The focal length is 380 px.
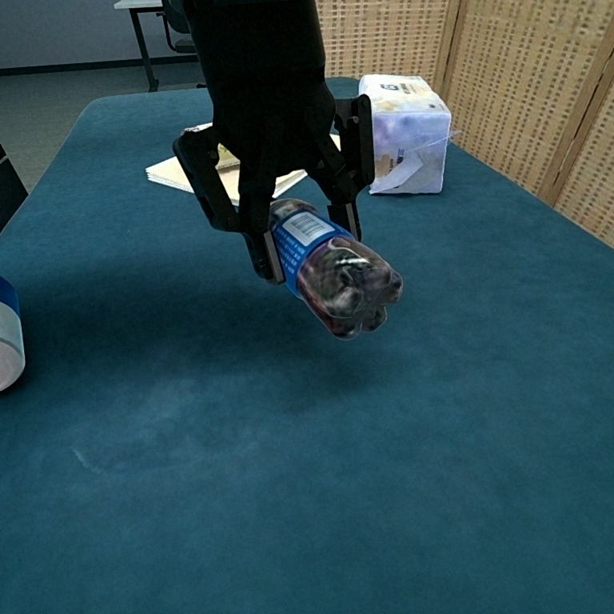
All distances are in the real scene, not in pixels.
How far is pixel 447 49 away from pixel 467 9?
0.10 m

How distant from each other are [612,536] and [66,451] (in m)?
0.35

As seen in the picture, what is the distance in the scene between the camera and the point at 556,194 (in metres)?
0.92

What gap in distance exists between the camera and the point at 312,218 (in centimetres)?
26.2

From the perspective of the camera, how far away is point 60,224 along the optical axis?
498 mm

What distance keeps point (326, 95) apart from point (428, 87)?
38.4cm

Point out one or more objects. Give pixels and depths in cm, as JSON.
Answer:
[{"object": "small soda bottle", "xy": [331, 256], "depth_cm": 23.3}]

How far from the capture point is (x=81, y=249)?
453 millimetres

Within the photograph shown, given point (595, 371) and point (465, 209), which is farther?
point (465, 209)

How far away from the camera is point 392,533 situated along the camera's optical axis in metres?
0.22

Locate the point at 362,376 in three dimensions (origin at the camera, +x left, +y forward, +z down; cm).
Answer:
(-4.5, 30.5, 5.6)

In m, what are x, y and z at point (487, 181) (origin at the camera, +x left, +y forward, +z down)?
(-0.266, 0.560, -0.186)

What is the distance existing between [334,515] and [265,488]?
46 mm

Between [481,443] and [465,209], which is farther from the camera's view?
[465,209]

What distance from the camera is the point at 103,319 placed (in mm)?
362

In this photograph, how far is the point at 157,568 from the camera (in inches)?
8.36

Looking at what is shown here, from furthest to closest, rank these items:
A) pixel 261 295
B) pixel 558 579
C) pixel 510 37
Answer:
pixel 510 37 > pixel 261 295 > pixel 558 579

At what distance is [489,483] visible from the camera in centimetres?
24.2
